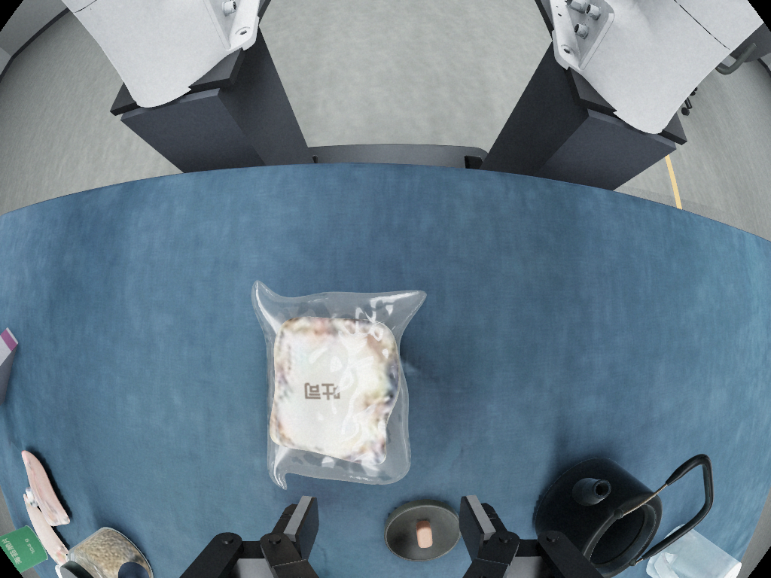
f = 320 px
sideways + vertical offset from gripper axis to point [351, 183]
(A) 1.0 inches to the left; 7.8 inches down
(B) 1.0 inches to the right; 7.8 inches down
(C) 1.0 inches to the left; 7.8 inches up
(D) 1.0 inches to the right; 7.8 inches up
C

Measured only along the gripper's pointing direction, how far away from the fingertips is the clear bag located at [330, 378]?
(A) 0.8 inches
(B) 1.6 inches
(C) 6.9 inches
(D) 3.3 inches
B

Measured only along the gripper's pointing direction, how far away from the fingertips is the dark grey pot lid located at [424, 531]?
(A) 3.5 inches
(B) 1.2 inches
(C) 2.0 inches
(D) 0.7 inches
C

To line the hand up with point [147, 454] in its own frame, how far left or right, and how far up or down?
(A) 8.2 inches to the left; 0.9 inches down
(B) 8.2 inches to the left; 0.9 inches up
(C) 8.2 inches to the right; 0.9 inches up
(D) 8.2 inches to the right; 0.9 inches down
A

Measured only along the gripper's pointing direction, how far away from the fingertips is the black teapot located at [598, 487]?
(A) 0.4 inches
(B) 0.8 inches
A

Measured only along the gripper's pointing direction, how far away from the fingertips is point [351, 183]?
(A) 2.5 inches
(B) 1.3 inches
A

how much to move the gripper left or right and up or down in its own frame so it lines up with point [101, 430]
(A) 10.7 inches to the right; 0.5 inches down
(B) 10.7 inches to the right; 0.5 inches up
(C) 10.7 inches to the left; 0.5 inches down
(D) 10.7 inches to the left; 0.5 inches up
C

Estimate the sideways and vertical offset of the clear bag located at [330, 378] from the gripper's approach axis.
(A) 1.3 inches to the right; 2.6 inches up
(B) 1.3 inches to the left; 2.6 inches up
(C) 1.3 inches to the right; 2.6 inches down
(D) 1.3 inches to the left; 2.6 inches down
B

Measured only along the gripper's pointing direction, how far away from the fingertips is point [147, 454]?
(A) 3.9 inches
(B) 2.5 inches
B

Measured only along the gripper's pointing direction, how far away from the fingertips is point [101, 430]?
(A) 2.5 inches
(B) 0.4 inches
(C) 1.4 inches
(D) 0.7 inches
A

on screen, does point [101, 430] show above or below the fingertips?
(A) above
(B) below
A

